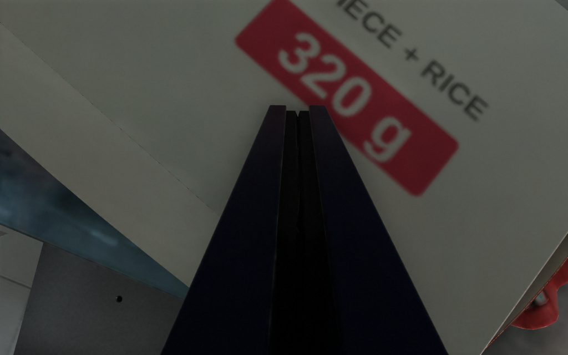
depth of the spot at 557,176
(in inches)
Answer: 4.0
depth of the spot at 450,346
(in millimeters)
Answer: 95
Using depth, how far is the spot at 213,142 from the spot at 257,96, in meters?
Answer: 0.016
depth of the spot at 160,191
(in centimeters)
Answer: 9.6
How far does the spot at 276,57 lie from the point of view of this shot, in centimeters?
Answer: 10.1
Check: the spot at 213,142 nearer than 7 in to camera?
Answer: yes
